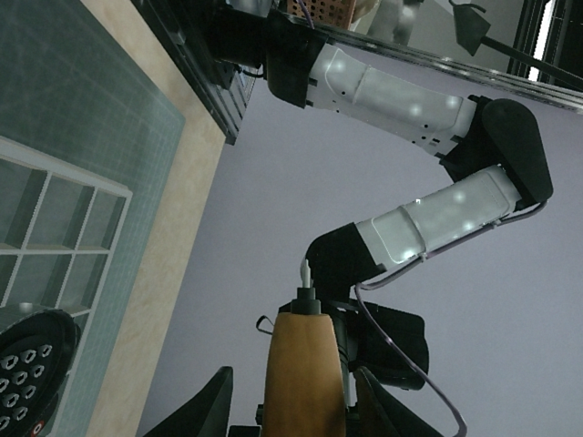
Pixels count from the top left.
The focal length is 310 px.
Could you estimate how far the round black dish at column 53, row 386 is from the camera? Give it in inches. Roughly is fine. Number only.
10
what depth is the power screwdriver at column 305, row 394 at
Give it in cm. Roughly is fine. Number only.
15
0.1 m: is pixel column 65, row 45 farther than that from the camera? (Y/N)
Y.
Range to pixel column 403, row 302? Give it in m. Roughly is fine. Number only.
0.70
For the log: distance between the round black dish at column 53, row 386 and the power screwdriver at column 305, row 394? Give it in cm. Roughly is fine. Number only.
25
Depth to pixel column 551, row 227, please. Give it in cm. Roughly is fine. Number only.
71
